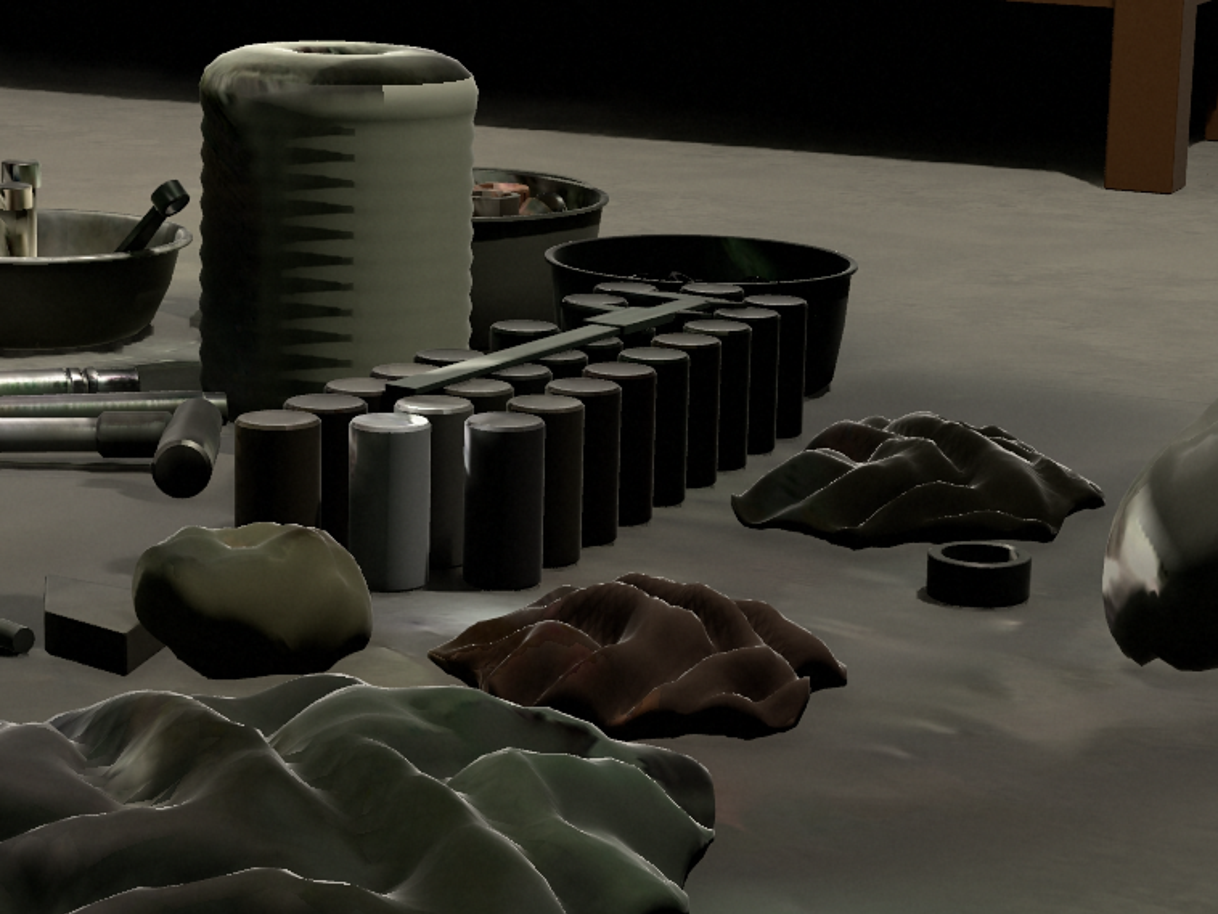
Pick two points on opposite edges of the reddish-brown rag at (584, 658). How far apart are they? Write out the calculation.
True span ≈ 18.3 cm
Edge pixels: (430, 660), (832, 655)
Apparent span = √((832 - 430)² + (660 - 655)²) = 402 px
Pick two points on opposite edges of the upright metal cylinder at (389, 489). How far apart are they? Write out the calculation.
True span ≈ 9.1 cm
Edge pixels: (389, 413), (389, 592)
Apparent span = 592 - 413 = 179 px
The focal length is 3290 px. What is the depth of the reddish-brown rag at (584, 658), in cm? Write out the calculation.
Distance = focal length · true span / apparent span = 3290 · 18.3 / 402 = 149.8 cm
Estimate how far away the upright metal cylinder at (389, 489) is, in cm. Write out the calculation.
Distance = focal length · true span / apparent span = 3290 · 9.1 / 179 = 167.3 cm
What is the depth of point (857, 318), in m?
2.509
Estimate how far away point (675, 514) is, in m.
1.859
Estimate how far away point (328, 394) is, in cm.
172.4
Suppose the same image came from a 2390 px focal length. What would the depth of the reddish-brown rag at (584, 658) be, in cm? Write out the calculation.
Distance = focal length · true span / apparent span = 2390 · 18.3 / 402 = 108.8 cm
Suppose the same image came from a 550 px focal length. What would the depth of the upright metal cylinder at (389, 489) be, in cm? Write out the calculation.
Distance = focal length · true span / apparent span = 550 · 9.1 / 179 = 28.0 cm
